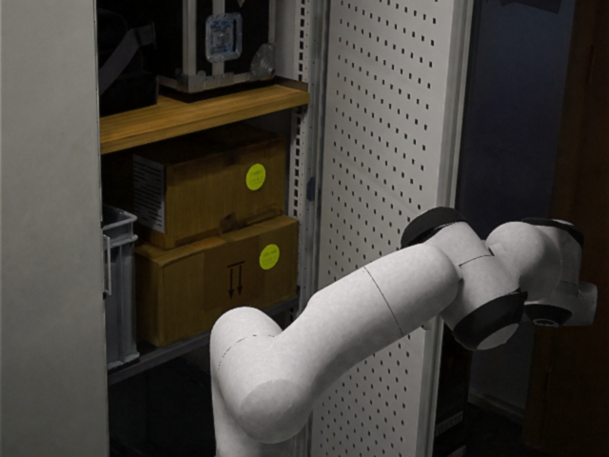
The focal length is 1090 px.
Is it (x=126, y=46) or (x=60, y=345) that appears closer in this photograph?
(x=60, y=345)

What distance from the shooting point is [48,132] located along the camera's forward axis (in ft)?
6.295

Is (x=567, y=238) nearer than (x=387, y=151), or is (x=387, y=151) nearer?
(x=567, y=238)

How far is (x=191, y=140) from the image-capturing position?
8.089 ft

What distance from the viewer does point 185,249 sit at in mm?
2362

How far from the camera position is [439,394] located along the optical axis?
10.368 ft

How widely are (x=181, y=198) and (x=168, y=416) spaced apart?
99.0 cm

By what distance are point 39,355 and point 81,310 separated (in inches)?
4.54

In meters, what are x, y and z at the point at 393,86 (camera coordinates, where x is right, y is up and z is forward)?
(0.168, 0.269, 2.065)

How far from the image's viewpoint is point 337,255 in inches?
95.30

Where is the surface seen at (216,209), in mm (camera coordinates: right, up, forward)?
(-195, 41, 2424)

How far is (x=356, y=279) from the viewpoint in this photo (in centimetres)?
145.8

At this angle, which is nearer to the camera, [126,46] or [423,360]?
[423,360]

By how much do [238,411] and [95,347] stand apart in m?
0.834

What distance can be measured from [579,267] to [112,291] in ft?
3.025

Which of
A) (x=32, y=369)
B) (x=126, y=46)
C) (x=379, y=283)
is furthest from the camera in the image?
(x=126, y=46)

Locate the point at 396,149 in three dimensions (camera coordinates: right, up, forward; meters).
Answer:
(0.178, 0.154, 2.112)

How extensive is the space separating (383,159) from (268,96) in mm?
397

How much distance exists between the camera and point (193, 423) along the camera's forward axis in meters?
3.038

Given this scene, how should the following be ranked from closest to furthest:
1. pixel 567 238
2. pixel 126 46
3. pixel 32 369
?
pixel 567 238 → pixel 32 369 → pixel 126 46

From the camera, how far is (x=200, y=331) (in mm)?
2434

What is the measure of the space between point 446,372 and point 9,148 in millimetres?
1676

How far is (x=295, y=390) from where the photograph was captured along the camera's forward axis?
4.495 ft
